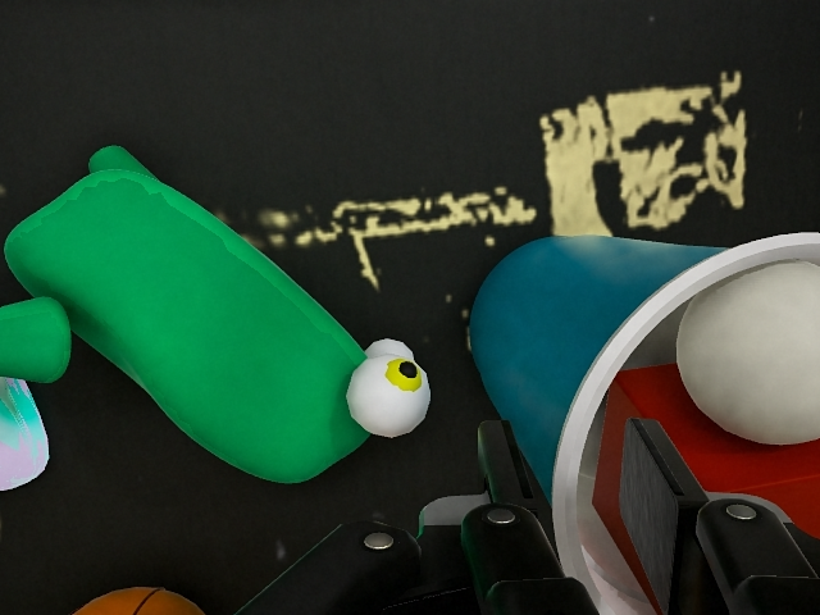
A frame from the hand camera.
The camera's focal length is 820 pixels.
Say whether the green toy creature near (185, 337) is left of the gripper.
A: No
B: Yes
Answer: B: Yes
Within 3.8 centimeters, is the end effector aimed at the spot at (704, 197)?
A: Yes
B: No
Answer: B: No
Per the end effector's camera, does it need to go up or down to point at the green toy creature near (185, 337)?
A: up
B: down
Answer: A: up
How much lateral travel brings the tool tip in line with the spot at (305, 281)?
A: 7 centimeters to the right
B: 7 centimeters to the left
Answer: B: 7 centimeters to the left
